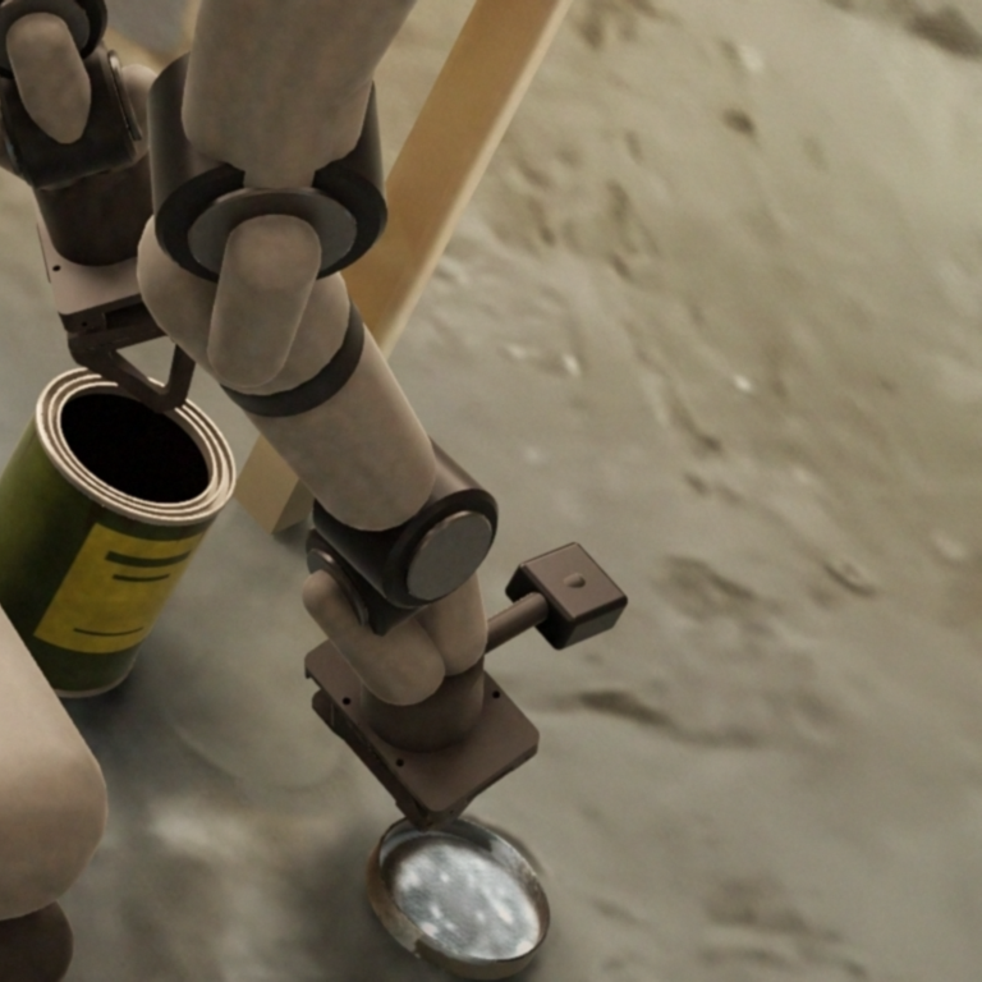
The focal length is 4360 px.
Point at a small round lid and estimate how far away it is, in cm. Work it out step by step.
Position in the image: (418, 889)
Edge pixels: (377, 843), (537, 949)
Span in pixels = sqrt((537 - 377)^2 + (949 - 843)^2) = 192 px
Actual span ≈ 9.4 cm
Depth = focal length * actual span / span in pixels = 4360 * 9.4 / 192 = 213.5 cm
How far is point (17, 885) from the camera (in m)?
1.767
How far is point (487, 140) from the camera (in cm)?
214.5
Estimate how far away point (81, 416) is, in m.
2.107
